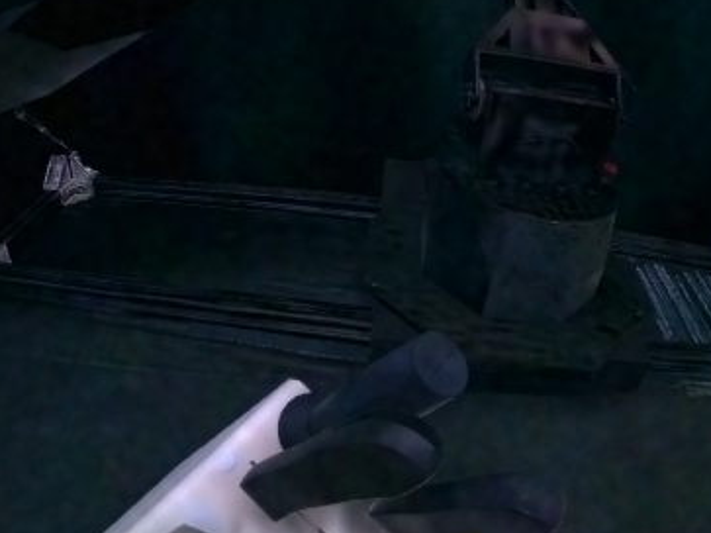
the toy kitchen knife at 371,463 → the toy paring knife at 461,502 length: 3.2 centimetres
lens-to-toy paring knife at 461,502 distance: 11.3 centimetres
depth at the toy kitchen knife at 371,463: 9.6 centimetres
